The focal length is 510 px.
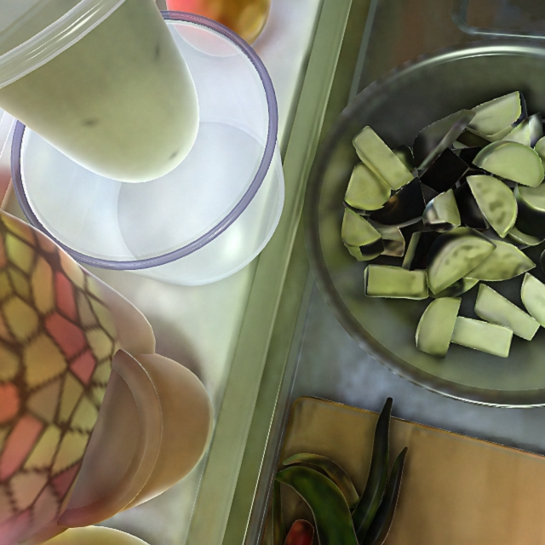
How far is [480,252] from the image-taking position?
14.58 inches

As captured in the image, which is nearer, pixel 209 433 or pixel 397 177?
pixel 209 433

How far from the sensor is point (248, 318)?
31.5cm

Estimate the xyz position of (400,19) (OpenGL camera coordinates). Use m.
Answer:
(0.121, 0.239, -0.479)

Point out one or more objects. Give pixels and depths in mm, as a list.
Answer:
- thin dark chilli [384,514]: 354 mm
- big green chilli [322,496]: 349 mm
- slim green chilli [366,514]: 354 mm
- eggplant slice [449,262]: 370 mm

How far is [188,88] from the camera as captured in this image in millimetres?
216

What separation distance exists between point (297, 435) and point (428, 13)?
39.8 cm

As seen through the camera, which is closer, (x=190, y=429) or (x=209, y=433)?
(x=190, y=429)

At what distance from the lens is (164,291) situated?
1.046ft

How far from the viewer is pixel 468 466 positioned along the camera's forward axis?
1.188ft

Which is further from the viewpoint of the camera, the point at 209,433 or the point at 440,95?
the point at 440,95

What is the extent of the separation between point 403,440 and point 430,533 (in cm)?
6.4

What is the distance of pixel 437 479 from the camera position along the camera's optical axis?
364 mm

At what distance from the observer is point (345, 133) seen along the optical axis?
0.39 m

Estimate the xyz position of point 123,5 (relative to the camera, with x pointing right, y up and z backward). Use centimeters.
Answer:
(-4.6, 8.2, -15.6)

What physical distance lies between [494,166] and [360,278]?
128 mm

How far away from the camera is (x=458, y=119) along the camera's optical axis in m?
0.37

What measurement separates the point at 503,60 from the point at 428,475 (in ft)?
1.03
